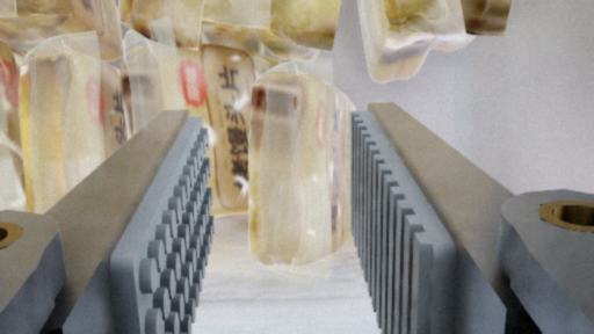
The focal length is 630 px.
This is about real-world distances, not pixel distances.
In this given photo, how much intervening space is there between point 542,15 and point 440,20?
4.6cm

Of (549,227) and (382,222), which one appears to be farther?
(382,222)

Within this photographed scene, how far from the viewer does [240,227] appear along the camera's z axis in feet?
0.770

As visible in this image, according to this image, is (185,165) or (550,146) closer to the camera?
(185,165)

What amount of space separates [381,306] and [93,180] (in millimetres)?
38

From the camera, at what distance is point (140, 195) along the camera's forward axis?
0.219 ft

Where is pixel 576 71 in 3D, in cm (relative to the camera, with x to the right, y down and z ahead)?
(7.7, -2.6, 17.4)

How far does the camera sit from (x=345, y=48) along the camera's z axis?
0.236 meters

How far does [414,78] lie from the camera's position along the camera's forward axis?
237 mm

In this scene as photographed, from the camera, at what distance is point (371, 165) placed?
3.27 inches

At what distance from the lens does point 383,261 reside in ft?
0.248

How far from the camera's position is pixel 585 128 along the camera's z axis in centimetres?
17.0

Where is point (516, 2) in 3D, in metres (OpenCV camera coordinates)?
(0.071, -0.053, 0.204)

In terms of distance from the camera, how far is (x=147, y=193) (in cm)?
6.9

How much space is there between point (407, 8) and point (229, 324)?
92mm

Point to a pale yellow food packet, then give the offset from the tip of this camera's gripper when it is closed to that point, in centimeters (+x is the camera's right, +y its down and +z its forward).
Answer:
(299, 117), offset (0.3, -1.5, 5.9)

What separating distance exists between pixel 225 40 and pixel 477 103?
97 millimetres

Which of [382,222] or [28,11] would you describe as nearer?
[382,222]
